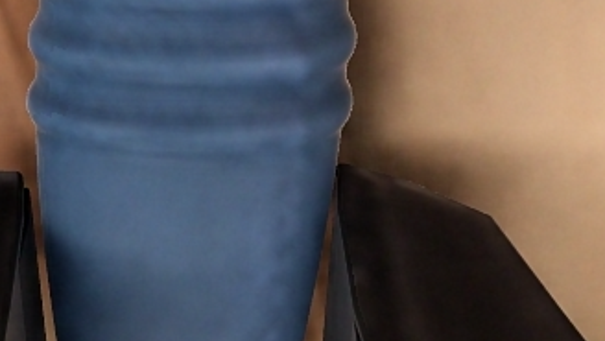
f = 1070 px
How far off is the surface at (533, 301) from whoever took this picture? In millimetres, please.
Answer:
About 75 mm.
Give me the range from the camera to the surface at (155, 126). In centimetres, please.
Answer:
About 7.4 cm.
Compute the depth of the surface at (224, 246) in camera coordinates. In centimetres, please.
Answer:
About 7.9 cm.
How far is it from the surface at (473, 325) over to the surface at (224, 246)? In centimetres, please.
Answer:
About 1.9 cm.
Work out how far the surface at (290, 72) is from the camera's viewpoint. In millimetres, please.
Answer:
About 74 mm.
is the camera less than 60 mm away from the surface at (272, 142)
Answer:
No.
